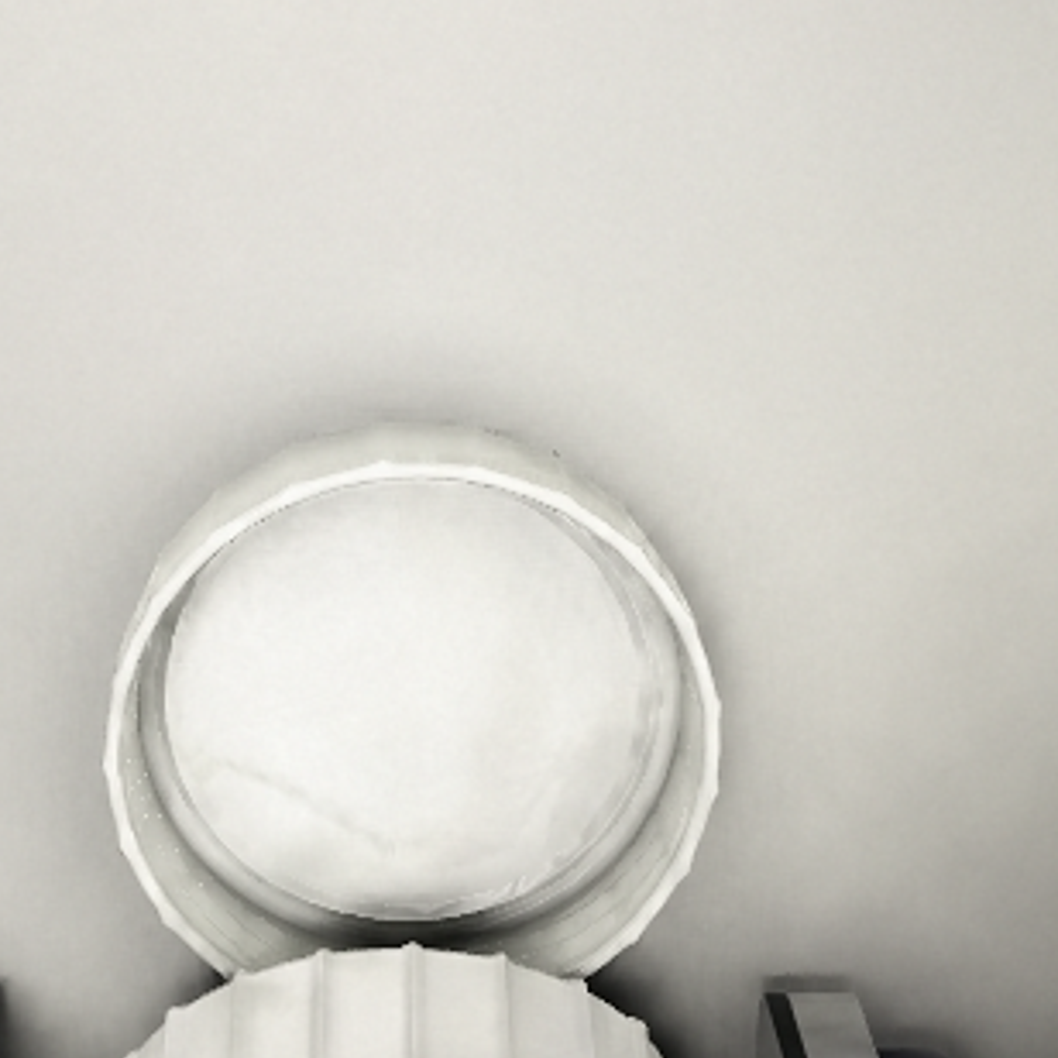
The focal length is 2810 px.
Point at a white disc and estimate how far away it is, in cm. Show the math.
Pixel: (486, 771)
Edges: (110, 702), (717, 696)
Span in pixels = √((717 - 110)² + (702 - 696)²) = 607 px
Real span ≈ 3.9 cm
Distance from the camera = focal length × real span / span in pixels = 2810 × 3.9 / 607 = 18.1 cm
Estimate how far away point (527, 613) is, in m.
0.191
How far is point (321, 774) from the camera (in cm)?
19.4
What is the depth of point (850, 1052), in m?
0.186
